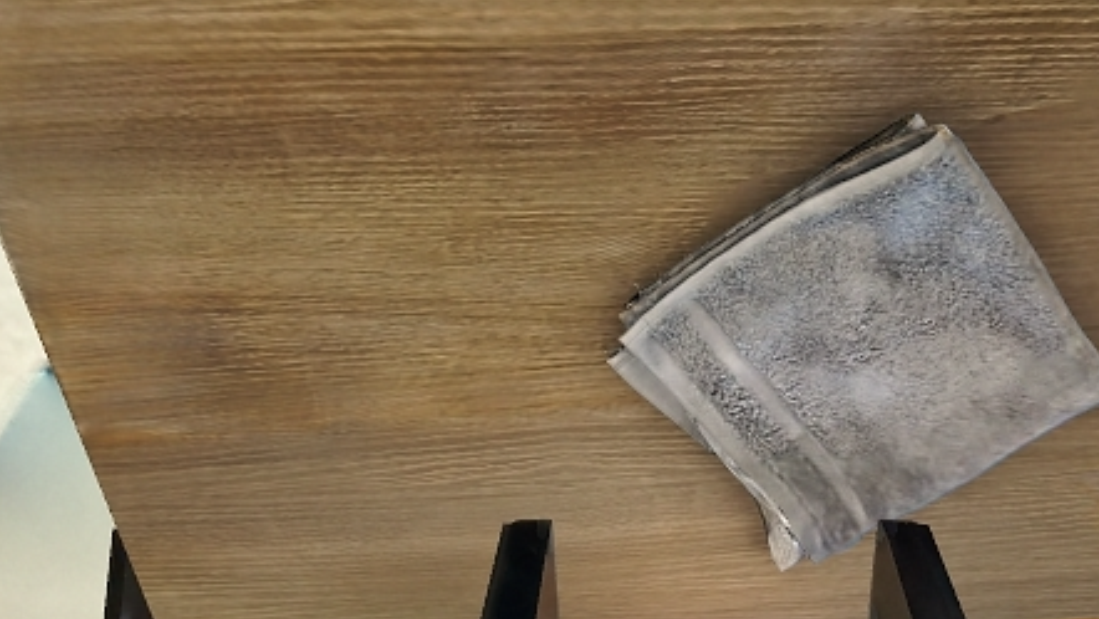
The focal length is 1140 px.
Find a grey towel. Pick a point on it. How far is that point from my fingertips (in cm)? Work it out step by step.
Where the fingertips would meet: pixel (711, 564), depth ≈ 17.3 cm
Grey towel: pixel (814, 321), depth ≈ 49.2 cm
Forward = object depth − fingertip depth = 49.2 − 17.3 = 31.9 cm
Right of the fingertips ≈ 6.1 cm
Down from the fingertips ≈ -5.7 cm
Distance = √(forward² + right² + down²) = √(31.9² + 6.1² + (-5.7)²) = 33.0 cm
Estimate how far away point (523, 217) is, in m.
0.486
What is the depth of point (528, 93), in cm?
45.6
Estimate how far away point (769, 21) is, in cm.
44.4
